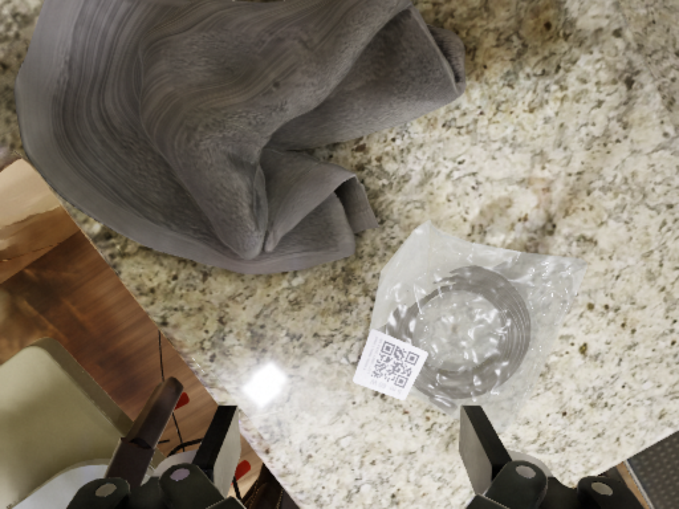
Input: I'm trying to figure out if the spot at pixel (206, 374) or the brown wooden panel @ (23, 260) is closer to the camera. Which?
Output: The spot at pixel (206, 374)
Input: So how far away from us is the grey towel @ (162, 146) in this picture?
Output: 29.8 centimetres
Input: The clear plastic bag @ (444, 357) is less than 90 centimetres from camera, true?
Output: Yes
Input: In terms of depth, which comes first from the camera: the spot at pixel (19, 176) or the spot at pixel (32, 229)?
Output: The spot at pixel (19, 176)
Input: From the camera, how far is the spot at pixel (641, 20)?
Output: 35.6 centimetres
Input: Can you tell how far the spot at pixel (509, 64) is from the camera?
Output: 37.4 centimetres
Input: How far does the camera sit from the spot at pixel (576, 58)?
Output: 37.5 centimetres
